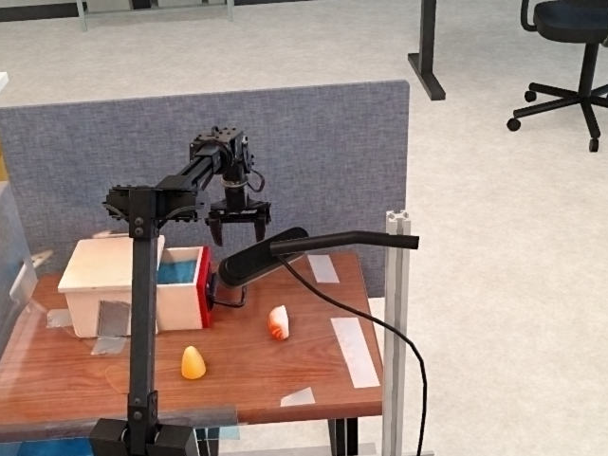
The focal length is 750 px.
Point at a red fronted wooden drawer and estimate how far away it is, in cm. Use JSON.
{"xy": [183, 298], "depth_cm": 114.4}
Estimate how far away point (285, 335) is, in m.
1.135
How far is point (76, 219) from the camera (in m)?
1.293
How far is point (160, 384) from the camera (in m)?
1.072
